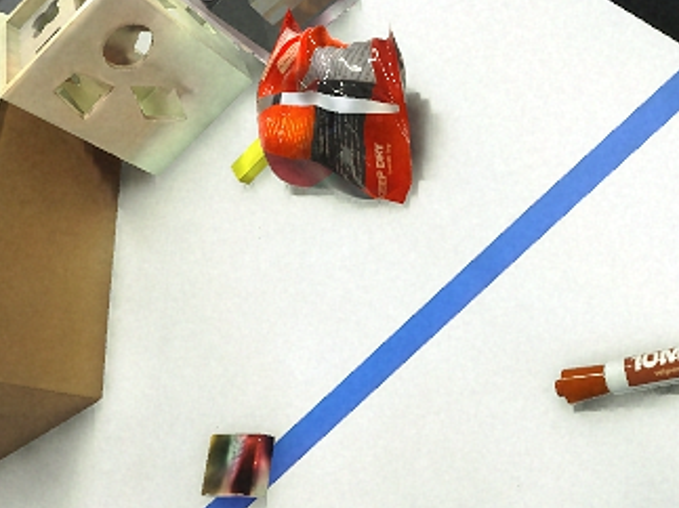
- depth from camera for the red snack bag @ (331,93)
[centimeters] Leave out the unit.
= 41.8
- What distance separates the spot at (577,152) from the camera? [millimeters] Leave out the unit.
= 343
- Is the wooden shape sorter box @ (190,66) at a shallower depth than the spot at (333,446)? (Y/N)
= N
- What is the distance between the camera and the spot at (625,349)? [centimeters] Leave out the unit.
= 27.9
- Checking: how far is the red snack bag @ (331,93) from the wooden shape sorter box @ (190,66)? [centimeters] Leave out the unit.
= 23.3
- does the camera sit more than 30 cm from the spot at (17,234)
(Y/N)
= Y
